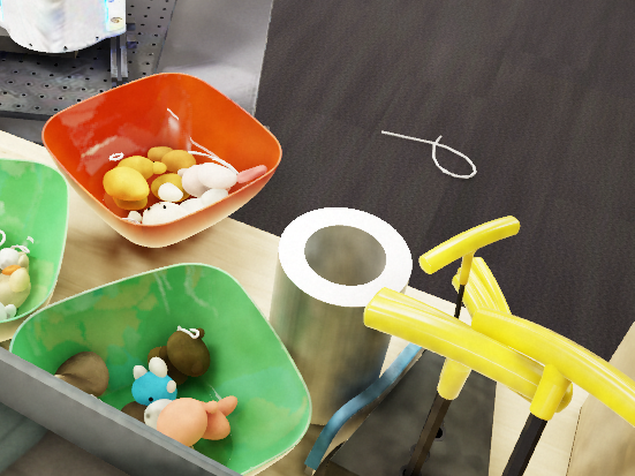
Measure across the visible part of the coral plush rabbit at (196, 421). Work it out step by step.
Actual span ≈ 5.8 cm
Opposite edges: (156, 423), (228, 421)
Span in pixels = √((228 − 156)² + (423 − 421)²) = 72 px
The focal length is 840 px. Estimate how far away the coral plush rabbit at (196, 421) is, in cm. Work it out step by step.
Depth = focal length × actual span ÷ span in pixels = 840 × 5.8 ÷ 72 = 67.7 cm
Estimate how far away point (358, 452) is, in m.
0.631
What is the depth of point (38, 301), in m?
0.730
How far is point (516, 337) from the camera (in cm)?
49.8
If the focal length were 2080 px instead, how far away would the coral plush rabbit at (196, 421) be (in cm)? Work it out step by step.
Depth = focal length × actual span ÷ span in pixels = 2080 × 5.8 ÷ 72 = 167.6 cm
